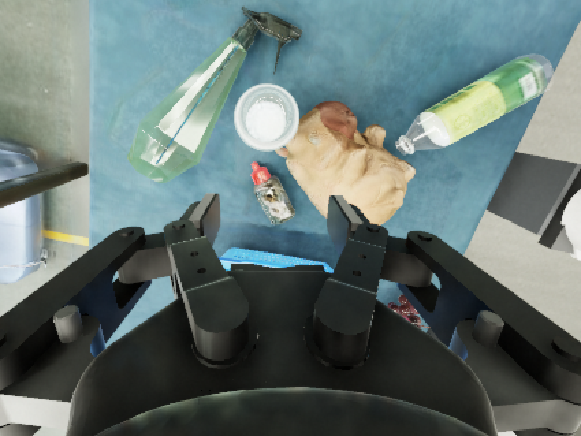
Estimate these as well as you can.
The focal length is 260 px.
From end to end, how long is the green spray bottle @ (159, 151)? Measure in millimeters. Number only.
192

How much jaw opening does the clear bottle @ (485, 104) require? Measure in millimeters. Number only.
65

